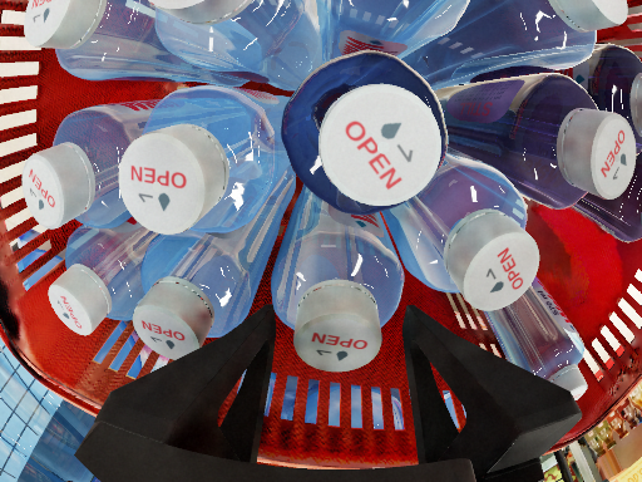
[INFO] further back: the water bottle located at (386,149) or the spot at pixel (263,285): The spot at pixel (263,285).
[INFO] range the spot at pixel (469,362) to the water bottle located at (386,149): 0.06 metres.
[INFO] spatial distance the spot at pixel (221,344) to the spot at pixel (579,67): 0.19 metres.
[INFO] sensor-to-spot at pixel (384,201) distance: 0.07 metres.
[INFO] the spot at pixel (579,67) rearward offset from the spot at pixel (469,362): 0.02 metres.
